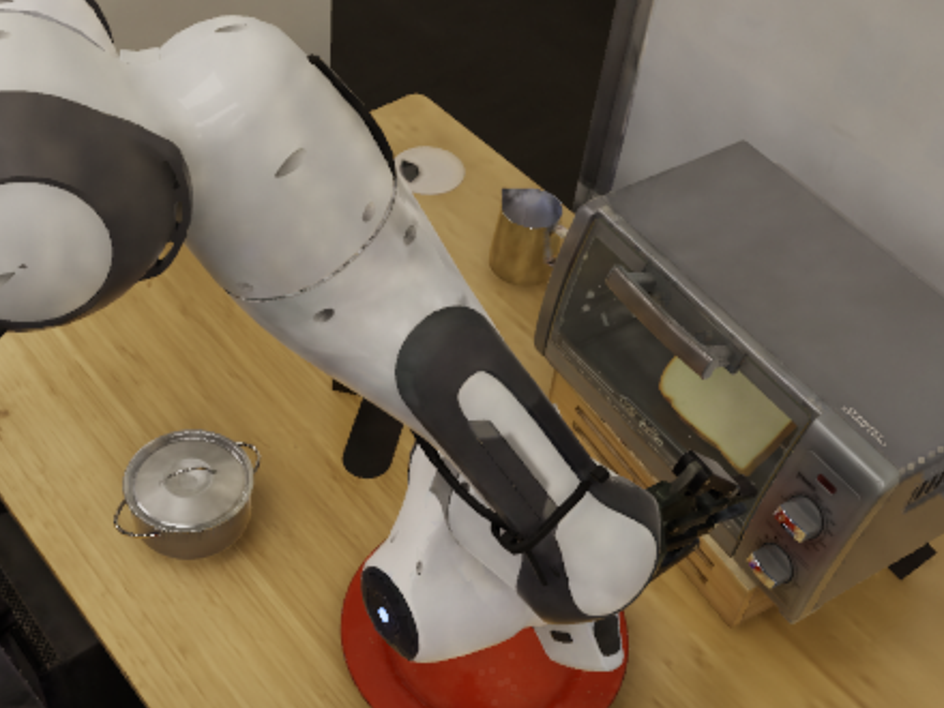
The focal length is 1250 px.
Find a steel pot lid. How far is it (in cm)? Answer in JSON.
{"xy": [179, 462], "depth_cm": 118.1}
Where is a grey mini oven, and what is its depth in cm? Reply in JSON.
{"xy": [839, 393], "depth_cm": 100.6}
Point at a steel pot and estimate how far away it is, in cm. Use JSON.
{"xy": [185, 541], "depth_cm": 115.1}
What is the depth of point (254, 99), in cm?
55.3
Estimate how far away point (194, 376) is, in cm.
132.9
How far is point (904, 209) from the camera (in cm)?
137.3
